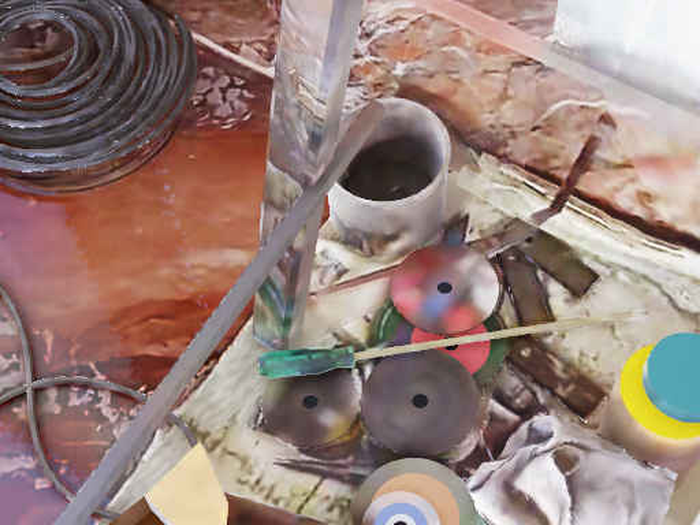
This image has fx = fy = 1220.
- sensor-to-surface at (x=447, y=495) distance: 103.1cm
- measured depth of the surface at (x=313, y=479): 105.1cm
- the black cable coil @ (x=67, y=134) depth estimate: 122.6cm
- the grinding disc @ (x=436, y=483) depth (from camera): 103.7cm
- the surface at (x=316, y=78) range from camera: 70.9cm
- Euclidean distance the grinding disc @ (x=436, y=483) to the black cable coil @ (x=67, y=134): 51.4cm
- direct distance the green handled screwdriver @ (x=309, y=356)–the surface at (x=313, y=479): 10.8cm
- the green handled screwdriver @ (x=309, y=356) depth (from camera): 108.2cm
